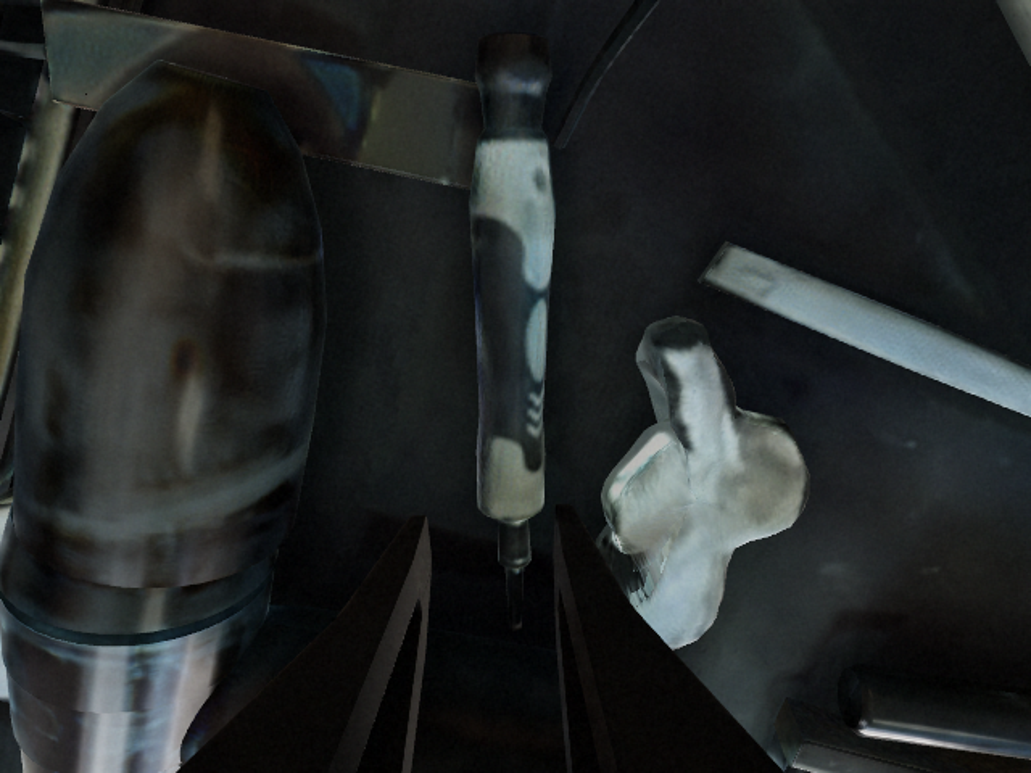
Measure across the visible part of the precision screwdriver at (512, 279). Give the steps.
True span ≈ 13.3 cm
Edges: (512, 31), (512, 630)
Apparent span = 630 − 31 = 599 px
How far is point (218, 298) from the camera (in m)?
0.11
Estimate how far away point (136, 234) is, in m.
0.10
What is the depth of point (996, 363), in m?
0.14
